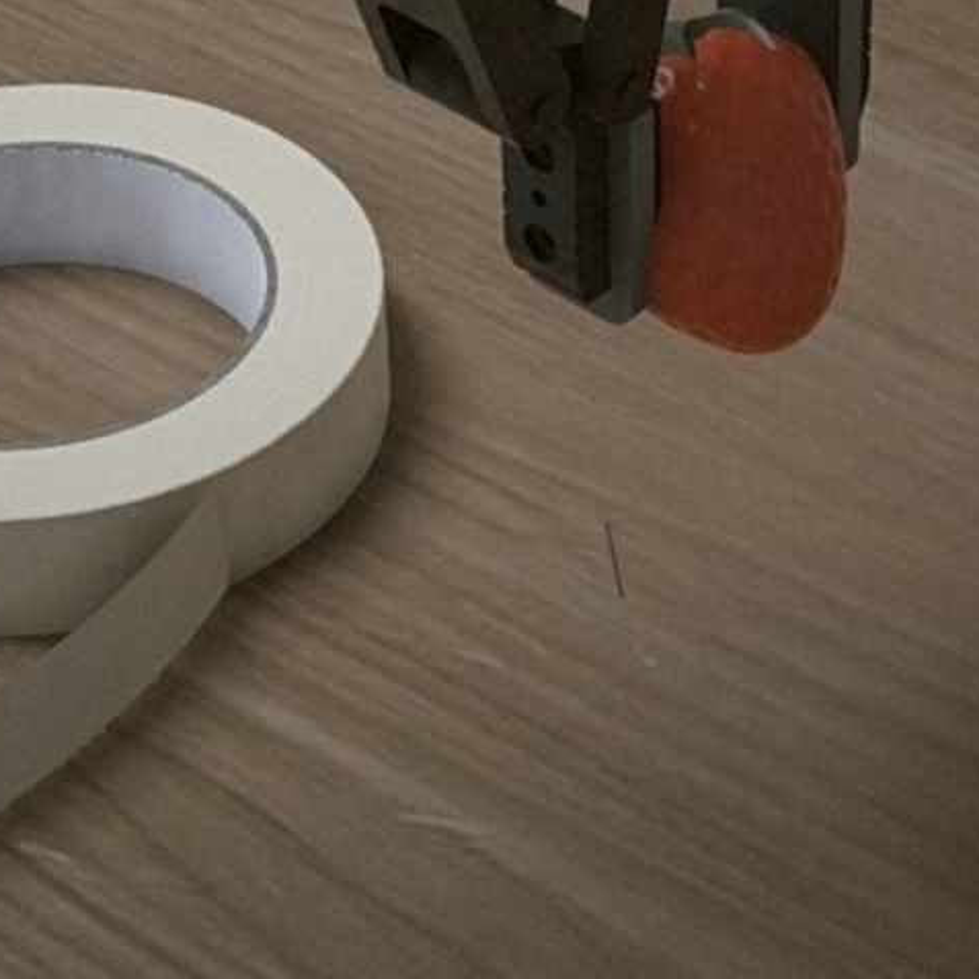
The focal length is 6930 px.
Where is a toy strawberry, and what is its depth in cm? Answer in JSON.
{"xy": [721, 171], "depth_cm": 97.5}
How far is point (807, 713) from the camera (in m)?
1.05
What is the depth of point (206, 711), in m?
1.06
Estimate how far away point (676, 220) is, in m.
0.98
